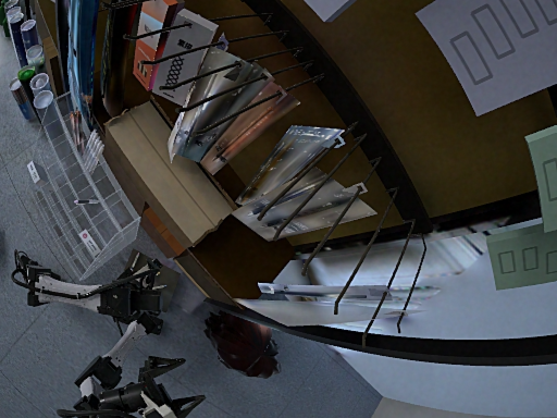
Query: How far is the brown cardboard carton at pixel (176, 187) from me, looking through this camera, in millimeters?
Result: 572
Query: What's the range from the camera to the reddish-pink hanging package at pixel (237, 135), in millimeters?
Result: 398
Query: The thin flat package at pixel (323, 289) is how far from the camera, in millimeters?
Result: 440
